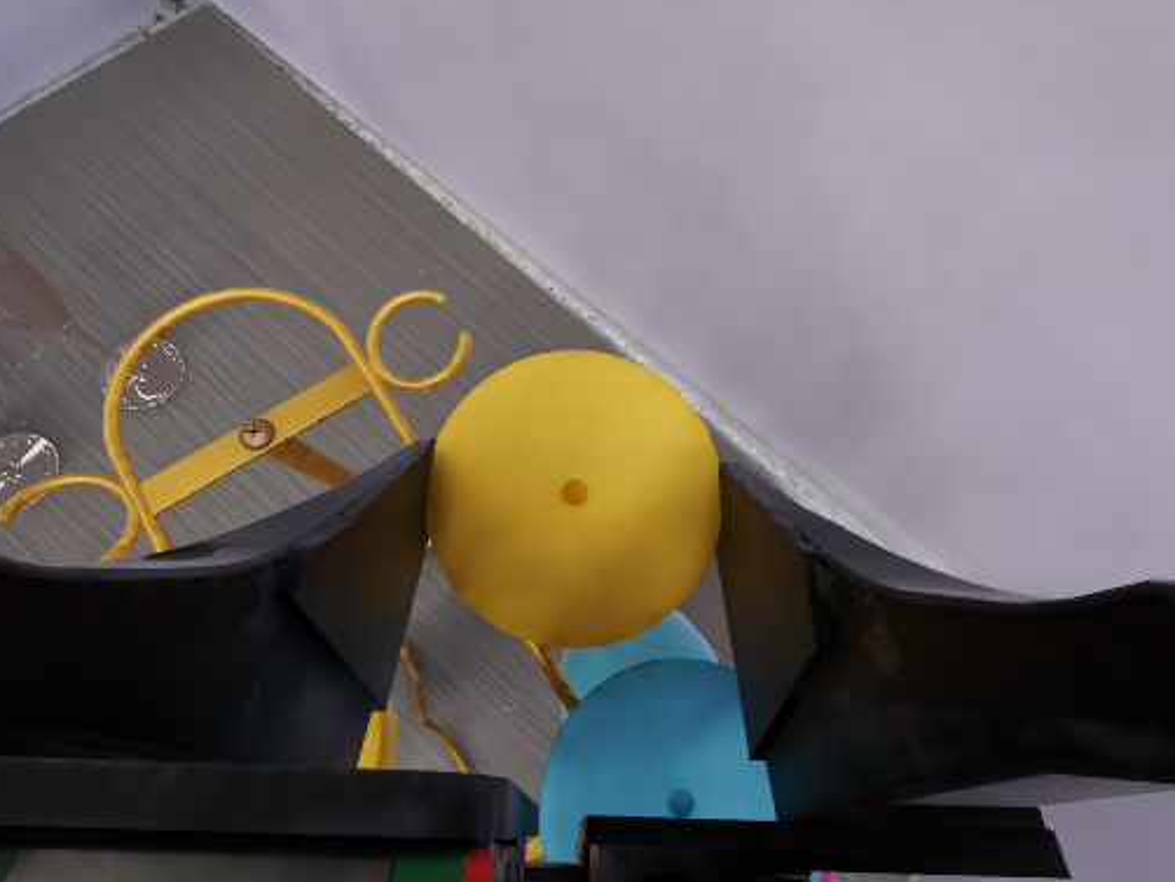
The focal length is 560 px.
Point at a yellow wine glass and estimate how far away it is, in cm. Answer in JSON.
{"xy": [567, 518], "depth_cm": 14.5}
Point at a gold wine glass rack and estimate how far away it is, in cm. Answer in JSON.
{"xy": [340, 394], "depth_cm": 18.1}
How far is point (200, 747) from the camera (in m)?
0.065
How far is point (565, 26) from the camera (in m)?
0.352
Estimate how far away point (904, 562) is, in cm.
8.7
